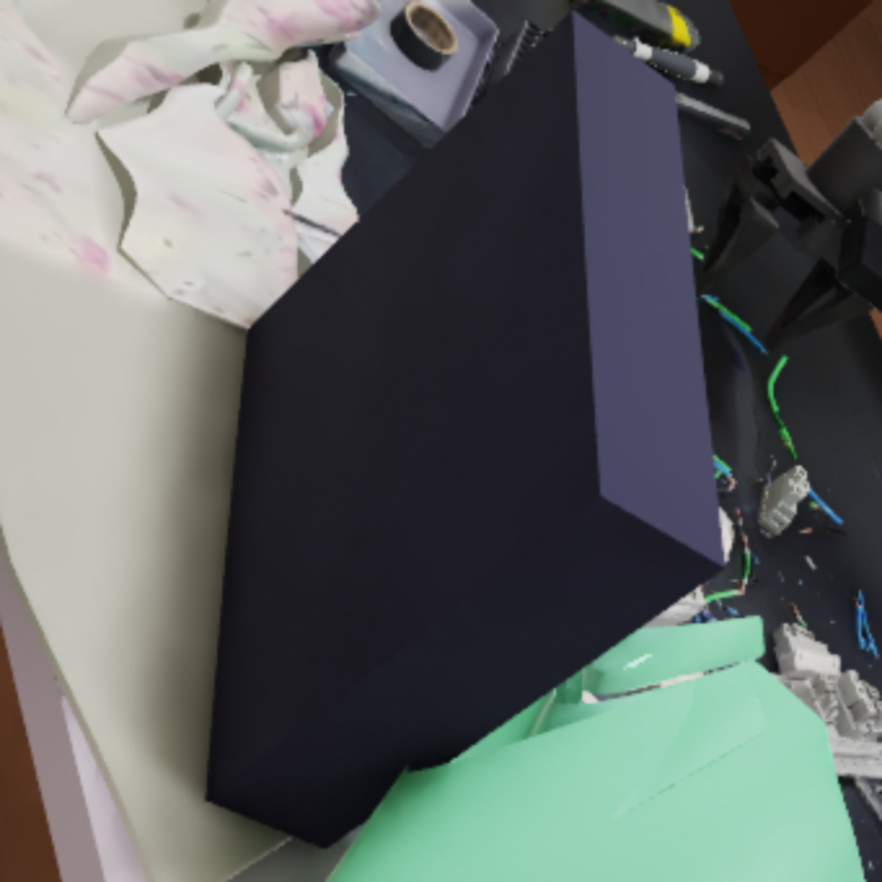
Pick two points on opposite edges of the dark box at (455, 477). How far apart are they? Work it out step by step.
True size ≈ 29.9 cm
Edge pixels: (212, 717), (690, 247)
Size in the image = √((690 - 212)² + (717 - 247)²) = 670 px
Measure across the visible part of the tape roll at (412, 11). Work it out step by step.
True size ≈ 4.4 cm
Edge pixels: (398, 11), (447, 60)
Size in the image = √((447 - 398)² + (60 - 11)²) = 69 px
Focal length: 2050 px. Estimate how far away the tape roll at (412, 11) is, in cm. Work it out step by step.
Depth = focal length × true size / size in the image = 2050 × 4.4 / 69 = 130.7 cm
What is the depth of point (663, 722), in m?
0.901
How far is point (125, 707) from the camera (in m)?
0.904
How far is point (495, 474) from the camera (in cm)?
82.3
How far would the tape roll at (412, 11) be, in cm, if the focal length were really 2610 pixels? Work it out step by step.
Depth = focal length × true size / size in the image = 2610 × 4.4 / 69 = 166.4 cm
